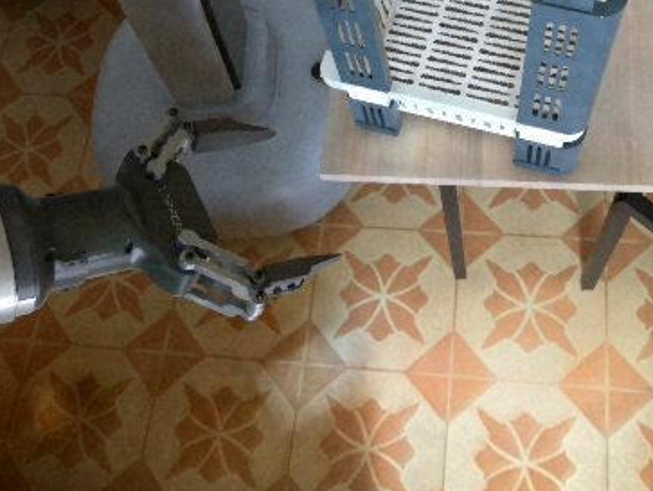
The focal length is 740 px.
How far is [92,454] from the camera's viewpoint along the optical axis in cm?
159.7

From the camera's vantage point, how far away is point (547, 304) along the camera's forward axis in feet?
4.888

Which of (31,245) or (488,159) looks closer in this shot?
(31,245)

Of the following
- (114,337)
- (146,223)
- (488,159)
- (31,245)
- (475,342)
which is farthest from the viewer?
(114,337)

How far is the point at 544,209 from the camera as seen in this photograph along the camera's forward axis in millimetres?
1552

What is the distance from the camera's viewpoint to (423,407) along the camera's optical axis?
4.863ft

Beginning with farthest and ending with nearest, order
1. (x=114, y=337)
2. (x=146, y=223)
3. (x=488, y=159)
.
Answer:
(x=114, y=337) > (x=488, y=159) > (x=146, y=223)

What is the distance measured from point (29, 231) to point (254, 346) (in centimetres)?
123.3

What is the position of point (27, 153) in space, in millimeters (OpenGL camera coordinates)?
(-724, 227, -1867)

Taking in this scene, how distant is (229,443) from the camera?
5.065 feet

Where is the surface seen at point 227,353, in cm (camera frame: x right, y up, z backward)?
(-20.5, -22.5, -160.3)

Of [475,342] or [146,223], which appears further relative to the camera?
[475,342]

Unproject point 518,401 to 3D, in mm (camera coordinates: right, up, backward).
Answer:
(380, -307, -1446)

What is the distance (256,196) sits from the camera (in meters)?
1.432

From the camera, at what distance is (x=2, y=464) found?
163.1 cm

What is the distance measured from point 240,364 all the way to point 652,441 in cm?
83.2

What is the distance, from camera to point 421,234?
1.593 metres

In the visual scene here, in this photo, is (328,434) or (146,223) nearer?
(146,223)

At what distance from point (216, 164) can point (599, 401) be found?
2.870 feet

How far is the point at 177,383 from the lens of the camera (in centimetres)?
160.6

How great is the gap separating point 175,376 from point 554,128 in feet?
3.674

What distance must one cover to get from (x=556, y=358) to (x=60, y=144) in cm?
126.9

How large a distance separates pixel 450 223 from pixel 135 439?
0.821 metres
